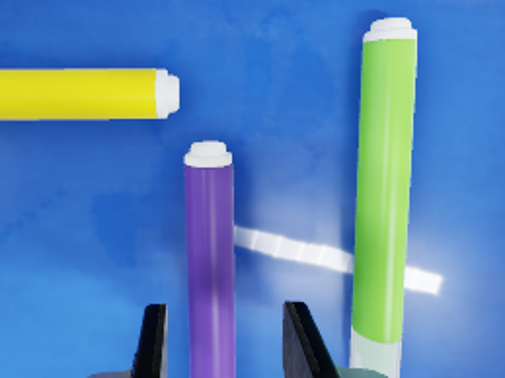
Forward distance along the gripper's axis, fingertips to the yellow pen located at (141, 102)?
0.7 cm.

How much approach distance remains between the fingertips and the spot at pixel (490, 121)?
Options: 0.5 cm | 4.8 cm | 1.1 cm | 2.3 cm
2.3 cm

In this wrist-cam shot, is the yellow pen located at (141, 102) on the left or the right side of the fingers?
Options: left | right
left

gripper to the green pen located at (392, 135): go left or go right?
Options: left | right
right

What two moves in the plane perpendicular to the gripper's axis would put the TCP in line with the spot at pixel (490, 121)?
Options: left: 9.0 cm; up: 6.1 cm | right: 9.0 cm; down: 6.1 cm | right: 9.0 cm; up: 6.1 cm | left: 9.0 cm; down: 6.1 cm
right: 9.0 cm; up: 6.1 cm

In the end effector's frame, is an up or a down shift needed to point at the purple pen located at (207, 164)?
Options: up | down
up

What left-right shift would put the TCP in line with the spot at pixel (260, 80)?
Right: 1.3 cm.

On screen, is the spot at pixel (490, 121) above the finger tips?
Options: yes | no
yes

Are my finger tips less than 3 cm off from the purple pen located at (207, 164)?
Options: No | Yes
No

